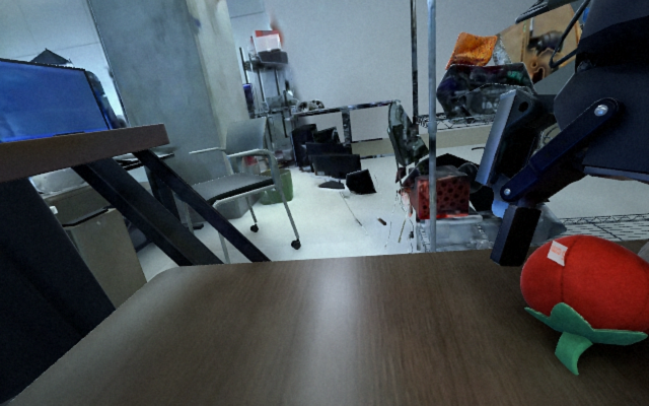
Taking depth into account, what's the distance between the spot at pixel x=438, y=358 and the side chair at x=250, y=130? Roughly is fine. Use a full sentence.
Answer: The 3D distance between the spot at pixel x=438, y=358 and the side chair at x=250, y=130 comes to 71 inches.
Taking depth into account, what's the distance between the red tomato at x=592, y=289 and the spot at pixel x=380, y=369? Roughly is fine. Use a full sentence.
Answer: The 3D distance between the red tomato at x=592, y=289 and the spot at pixel x=380, y=369 comes to 4 inches.
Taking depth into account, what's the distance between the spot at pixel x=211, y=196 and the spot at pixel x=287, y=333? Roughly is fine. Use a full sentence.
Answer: The 3D distance between the spot at pixel x=211, y=196 and the spot at pixel x=287, y=333 comes to 57 inches.
